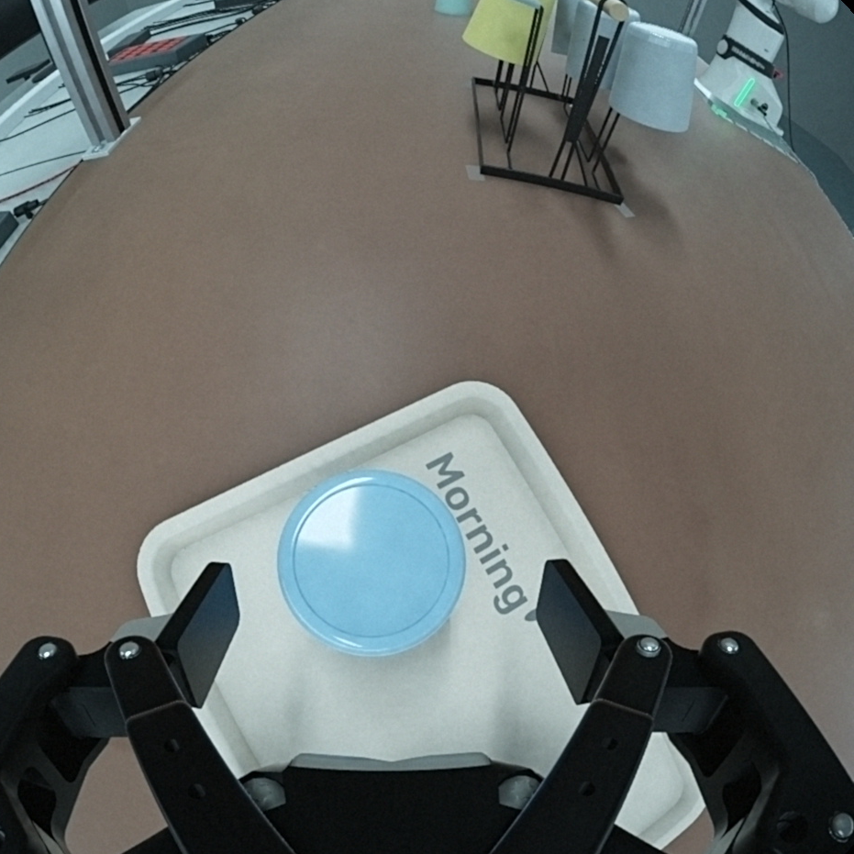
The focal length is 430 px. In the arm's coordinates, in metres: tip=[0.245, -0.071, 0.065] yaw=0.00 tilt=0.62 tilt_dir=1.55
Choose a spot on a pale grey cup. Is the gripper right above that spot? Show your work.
Pale grey cup: pixel (654, 56)
Where the gripper would land: (383, 579)
Error right in the picture ≈ 0.196 m
Error up in the picture ≈ 0.318 m
Picture right, in the arm's axes = (cos(yaw), sin(yaw)) = (cos(0.00), sin(0.00)) = (1.000, 0.000)
Picture up, in the arm's axes = (-sin(yaw), cos(yaw)) = (0.000, 1.000)
Move = error right × picture right + error up × picture up = 0.196 × (1.000, 0.000) + 0.318 × (0.000, 1.000) = (0.196, 0.318) m
New position = tip + move = (0.245, -0.071) + (0.196, 0.318) = (0.441, 0.247) m
Distance to move = √(0.196² + 0.318²) = 0.374 m
Lined up (within 0.02 m)? 0.374 ≥ 0.02, so no
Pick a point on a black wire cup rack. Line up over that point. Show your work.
Black wire cup rack: pixel (590, 86)
Where the gripper would land: (383, 579)
Error right in the picture ≈ 0.149 m
Error up in the picture ≈ 0.310 m
Picture right, in the arm's axes = (cos(yaw), sin(yaw)) = (cos(0.00), sin(0.00)) = (1.000, 0.000)
Picture up, in the arm's axes = (-sin(yaw), cos(yaw)) = (0.000, 1.000)
Move = error right × picture right + error up × picture up = 0.149 × (1.000, 0.000) + 0.310 × (0.000, 1.000) = (0.149, 0.310) m
New position = tip + move = (0.245, -0.071) + (0.149, 0.310) = (0.394, 0.239) m
Distance to move = √(0.149² + 0.310²) = 0.344 m
Lined up before moving (within 0.02 m)? 0.344 ≥ 0.02, so no
